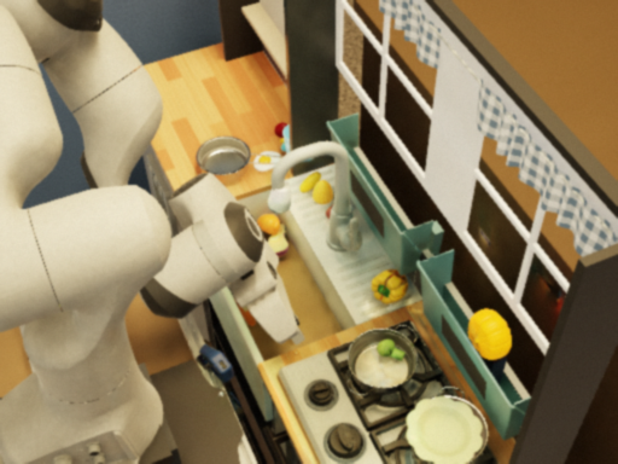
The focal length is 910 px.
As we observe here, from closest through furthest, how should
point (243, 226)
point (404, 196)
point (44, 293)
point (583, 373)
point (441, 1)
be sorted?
point (44, 293)
point (583, 373)
point (441, 1)
point (243, 226)
point (404, 196)

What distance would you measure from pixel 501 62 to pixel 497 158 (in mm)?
413

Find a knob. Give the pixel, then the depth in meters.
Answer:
(321, 396), 1.266 meters

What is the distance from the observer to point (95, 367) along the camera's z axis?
0.990m

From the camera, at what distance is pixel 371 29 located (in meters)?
1.581

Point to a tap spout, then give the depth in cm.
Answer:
(280, 198), 131.8 cm

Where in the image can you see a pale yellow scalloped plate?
[437, 435]

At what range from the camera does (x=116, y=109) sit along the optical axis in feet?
3.706

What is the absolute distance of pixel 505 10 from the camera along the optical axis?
5.178ft

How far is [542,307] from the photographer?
1.360 metres

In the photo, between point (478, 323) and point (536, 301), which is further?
point (536, 301)

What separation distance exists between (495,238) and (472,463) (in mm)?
410

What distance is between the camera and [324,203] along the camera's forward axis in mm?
1531

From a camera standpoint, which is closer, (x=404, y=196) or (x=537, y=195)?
(x=537, y=195)

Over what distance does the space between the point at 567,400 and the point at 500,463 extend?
10.77 inches

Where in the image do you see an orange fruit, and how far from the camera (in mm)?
(269, 227), 1561 mm

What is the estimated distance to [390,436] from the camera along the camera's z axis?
1.242m

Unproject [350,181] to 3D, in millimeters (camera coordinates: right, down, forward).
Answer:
(66, -79, 1433)

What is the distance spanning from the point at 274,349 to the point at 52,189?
31.78 inches

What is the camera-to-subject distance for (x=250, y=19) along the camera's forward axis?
167.1 centimetres

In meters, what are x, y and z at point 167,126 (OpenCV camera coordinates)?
(-0.260, -0.193, 1.661)
